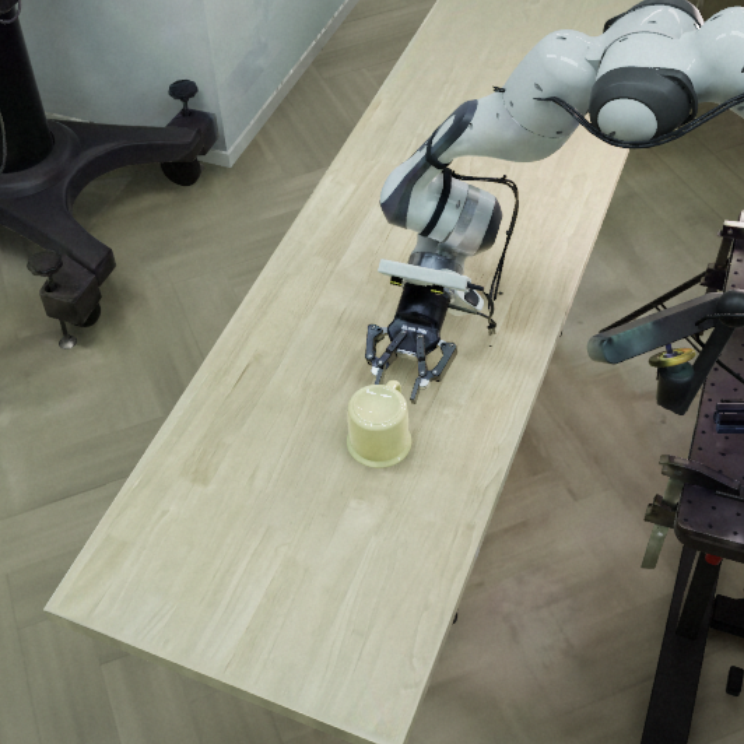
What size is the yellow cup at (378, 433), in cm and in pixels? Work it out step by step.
Actual span ≈ 12.1 cm
Endpoints: (378, 384), (378, 468)
Span in the image = 468 − 384 = 84 px
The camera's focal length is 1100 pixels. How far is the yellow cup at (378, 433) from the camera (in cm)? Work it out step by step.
Depth = focal length × actual span ÷ span in the image = 1100 × 12.1 ÷ 84 = 158.5 cm
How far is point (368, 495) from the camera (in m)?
1.561
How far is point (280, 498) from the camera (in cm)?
157.2
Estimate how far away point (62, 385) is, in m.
2.698
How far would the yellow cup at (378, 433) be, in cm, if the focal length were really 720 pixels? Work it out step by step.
Depth = focal length × actual span ÷ span in the image = 720 × 12.1 ÷ 84 = 103.7 cm
